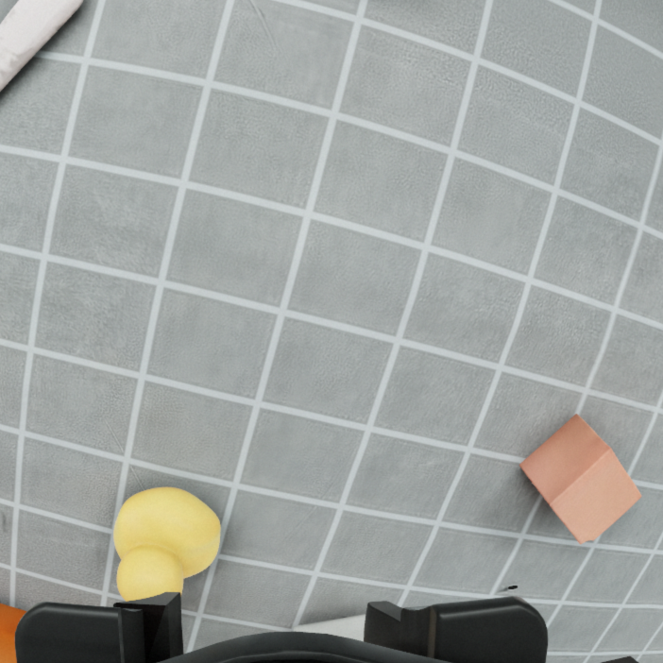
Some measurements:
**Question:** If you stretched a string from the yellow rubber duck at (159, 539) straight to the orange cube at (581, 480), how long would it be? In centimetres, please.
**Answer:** 17.3

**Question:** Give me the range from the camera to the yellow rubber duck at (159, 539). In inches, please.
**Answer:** 8.7

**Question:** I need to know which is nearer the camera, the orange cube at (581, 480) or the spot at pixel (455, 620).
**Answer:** spot at pixel (455, 620)

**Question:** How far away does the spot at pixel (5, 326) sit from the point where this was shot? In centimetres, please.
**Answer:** 21.3

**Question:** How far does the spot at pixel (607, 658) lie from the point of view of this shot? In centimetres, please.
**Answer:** 31.2

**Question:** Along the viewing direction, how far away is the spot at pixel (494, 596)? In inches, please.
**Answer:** 11.0

